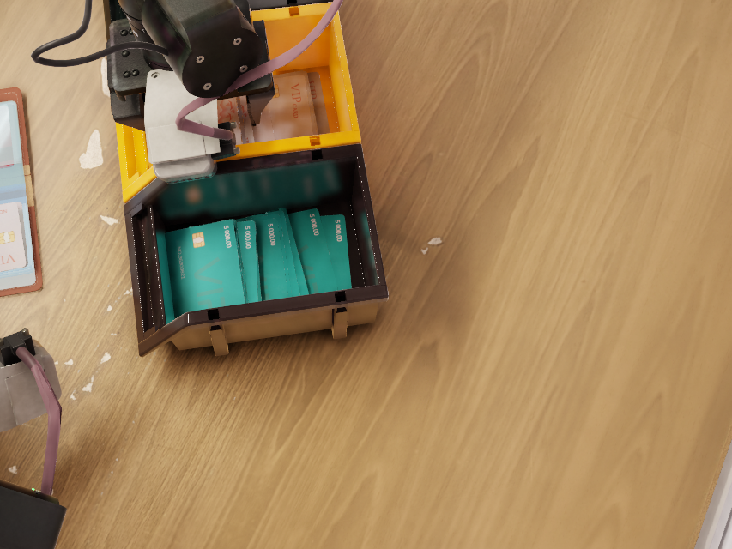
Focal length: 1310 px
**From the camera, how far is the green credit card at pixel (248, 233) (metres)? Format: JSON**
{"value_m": 0.986}

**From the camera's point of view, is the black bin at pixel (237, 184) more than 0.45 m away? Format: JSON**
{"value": true}

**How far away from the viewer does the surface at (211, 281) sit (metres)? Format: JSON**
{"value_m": 0.972}

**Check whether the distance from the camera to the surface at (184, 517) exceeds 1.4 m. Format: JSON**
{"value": false}

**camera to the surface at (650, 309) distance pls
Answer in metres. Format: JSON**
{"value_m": 0.992}

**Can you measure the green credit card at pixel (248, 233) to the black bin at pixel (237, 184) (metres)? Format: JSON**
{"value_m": 0.048}

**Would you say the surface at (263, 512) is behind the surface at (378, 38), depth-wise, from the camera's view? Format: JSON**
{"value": false}

